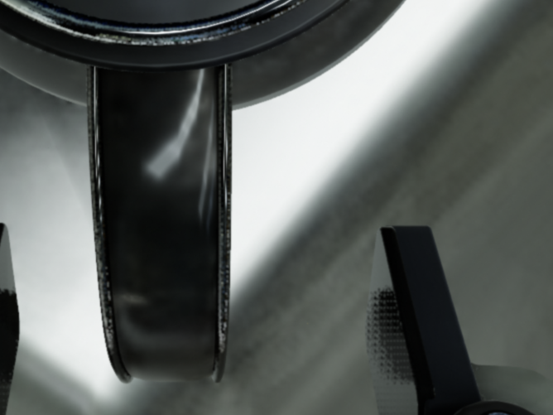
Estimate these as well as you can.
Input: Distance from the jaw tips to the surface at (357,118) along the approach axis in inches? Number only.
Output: 6.8
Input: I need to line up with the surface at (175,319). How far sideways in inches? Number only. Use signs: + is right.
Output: -0.1
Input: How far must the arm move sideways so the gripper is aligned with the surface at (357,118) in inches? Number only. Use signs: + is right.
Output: 2.1
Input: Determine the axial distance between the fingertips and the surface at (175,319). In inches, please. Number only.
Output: 0.3
